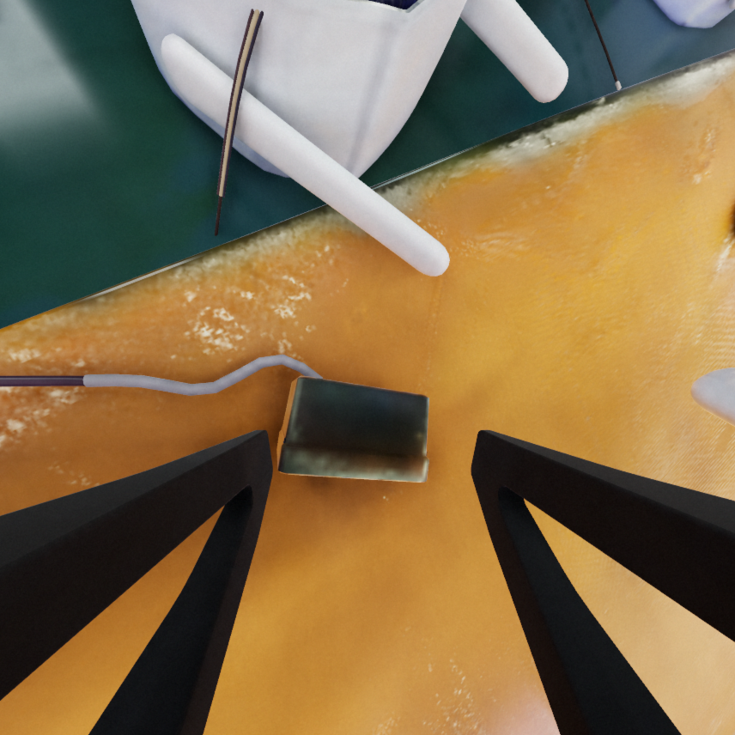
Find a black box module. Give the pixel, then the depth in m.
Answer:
(332, 415), 0.092 m

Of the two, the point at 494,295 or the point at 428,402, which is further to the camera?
the point at 494,295

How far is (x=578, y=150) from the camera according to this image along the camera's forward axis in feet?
0.642

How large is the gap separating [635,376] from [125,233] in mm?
296

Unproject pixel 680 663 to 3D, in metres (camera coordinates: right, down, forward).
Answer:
(0.219, 0.208, 0.191)

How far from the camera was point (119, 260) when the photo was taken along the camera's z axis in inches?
4.48

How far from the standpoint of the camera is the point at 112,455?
103 mm

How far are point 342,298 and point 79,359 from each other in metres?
0.105

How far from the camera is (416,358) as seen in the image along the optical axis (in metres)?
0.147

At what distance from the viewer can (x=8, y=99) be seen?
0.359 feet

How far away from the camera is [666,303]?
21.4 cm

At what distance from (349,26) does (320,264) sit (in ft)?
0.231

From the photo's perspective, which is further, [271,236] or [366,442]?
[271,236]

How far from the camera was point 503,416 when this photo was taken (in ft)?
0.527

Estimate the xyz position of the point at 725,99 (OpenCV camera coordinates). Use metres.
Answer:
(0.286, -0.212, 0.256)

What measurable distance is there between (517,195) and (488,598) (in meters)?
0.228

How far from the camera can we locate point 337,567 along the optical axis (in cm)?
12.5

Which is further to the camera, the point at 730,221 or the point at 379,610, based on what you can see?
the point at 730,221
